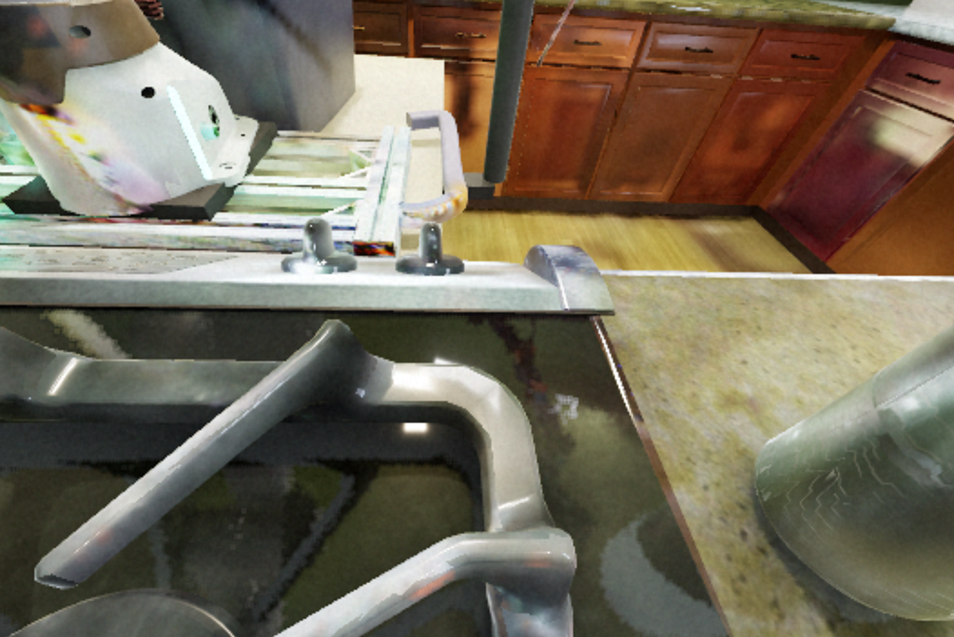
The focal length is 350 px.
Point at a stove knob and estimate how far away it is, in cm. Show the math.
Location: (432, 242)
Edges: (429, 221), (429, 275)
Apparent size = 275 - 221 = 54 px
True size ≈ 3.3 cm
Depth = focal length × true size / apparent size = 350 × 3.3 / 54 = 21.4 cm
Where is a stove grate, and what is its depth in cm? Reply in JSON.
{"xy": [534, 623], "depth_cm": 7.8}
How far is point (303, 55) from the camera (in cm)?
47.5
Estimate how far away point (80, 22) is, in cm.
24.3
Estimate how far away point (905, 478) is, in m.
0.083
